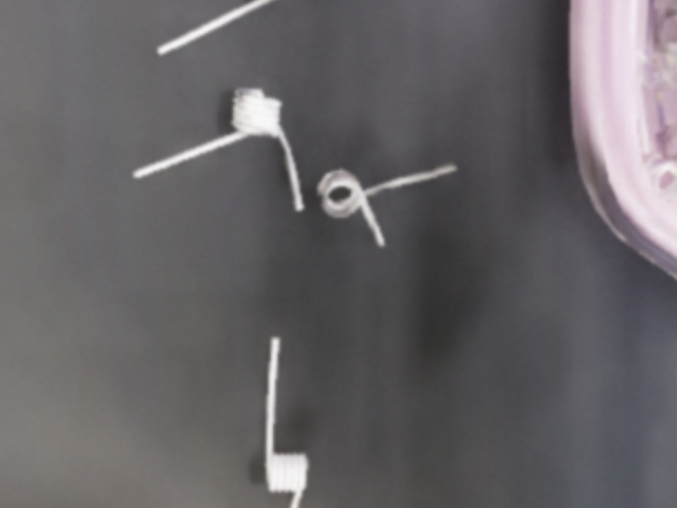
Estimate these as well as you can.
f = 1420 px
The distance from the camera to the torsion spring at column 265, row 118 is one hundred thirty-three millimetres.
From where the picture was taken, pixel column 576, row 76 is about one hundred thirty-four millimetres away.
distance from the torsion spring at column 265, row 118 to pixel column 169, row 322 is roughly twenty-four millimetres
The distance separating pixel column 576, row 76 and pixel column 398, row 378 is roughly thirty-five millimetres.
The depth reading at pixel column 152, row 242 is one hundred forty millimetres.
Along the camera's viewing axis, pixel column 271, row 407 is one hundred forty-four millimetres out.
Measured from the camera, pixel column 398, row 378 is one hundred forty-six millimetres away.
